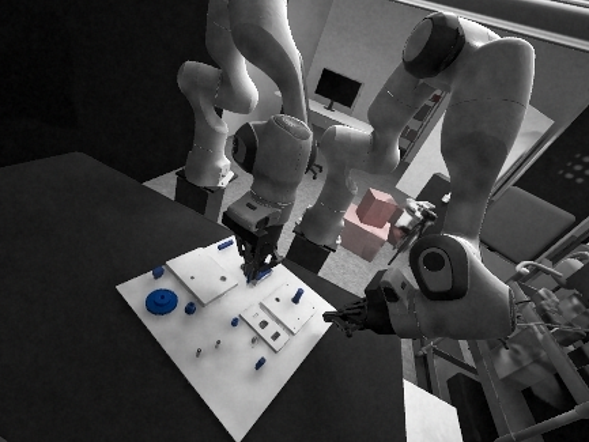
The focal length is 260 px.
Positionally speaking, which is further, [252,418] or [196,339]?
[196,339]

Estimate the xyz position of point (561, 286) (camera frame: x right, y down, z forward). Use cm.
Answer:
(128.9, 32.4, 133.5)

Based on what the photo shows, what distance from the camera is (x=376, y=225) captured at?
93.56 inches

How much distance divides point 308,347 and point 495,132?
20.76 inches

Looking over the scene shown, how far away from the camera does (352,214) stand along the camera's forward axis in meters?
2.445

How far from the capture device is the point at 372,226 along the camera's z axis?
7.806 feet

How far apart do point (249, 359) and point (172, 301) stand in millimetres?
204

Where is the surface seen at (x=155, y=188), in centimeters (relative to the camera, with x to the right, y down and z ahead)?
(-118.8, -26.9, 212.9)

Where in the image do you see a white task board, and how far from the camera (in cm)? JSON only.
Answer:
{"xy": [225, 294], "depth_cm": 61.0}

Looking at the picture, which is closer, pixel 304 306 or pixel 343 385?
pixel 343 385

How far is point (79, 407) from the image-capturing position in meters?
0.361

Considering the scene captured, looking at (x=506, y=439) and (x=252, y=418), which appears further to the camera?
(x=506, y=439)

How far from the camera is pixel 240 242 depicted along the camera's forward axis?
0.565 m

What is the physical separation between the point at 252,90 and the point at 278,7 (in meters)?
0.377

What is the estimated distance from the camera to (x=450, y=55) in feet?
1.505

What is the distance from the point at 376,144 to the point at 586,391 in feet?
3.354

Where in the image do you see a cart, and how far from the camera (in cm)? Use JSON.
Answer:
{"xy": [533, 418], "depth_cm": 114.0}

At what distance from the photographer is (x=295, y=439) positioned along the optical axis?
0.435m

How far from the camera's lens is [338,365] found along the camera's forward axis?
579mm
